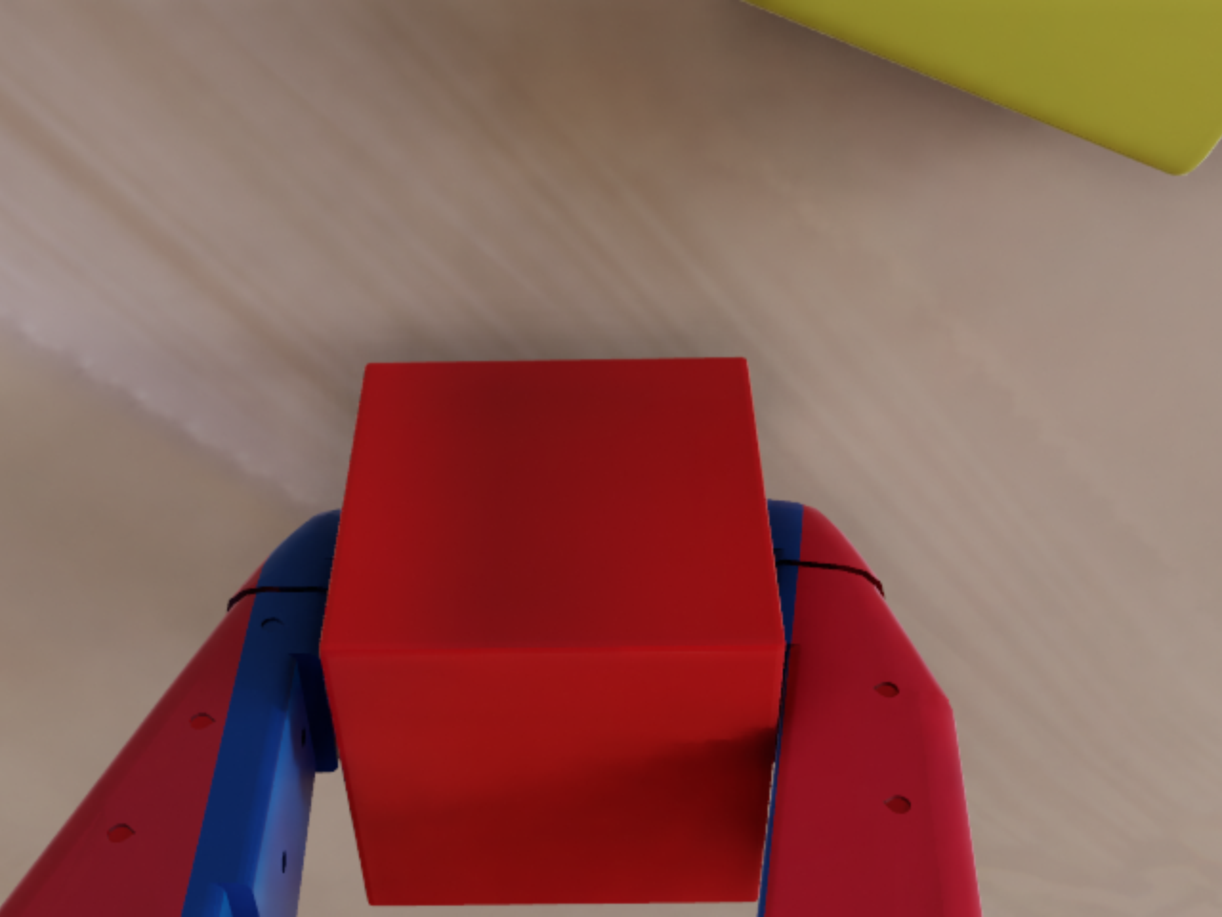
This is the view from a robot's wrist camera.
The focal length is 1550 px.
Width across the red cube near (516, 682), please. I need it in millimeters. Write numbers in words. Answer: Thirty millimetres
